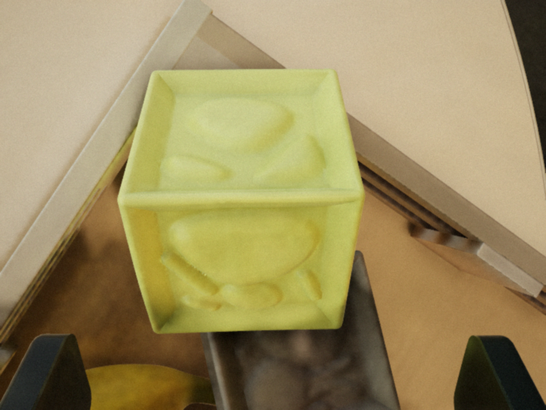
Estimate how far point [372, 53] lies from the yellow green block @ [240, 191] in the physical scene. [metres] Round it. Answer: approximately 0.14 m
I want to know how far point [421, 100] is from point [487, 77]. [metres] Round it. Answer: approximately 0.03 m
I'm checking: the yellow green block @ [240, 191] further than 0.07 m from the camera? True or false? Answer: true
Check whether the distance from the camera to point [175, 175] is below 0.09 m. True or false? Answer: false
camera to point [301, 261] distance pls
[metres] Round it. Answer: approximately 0.13 m
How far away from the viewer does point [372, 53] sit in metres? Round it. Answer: approximately 0.22 m
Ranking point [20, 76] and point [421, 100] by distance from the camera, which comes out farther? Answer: point [421, 100]
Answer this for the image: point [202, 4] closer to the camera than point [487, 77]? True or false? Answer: true
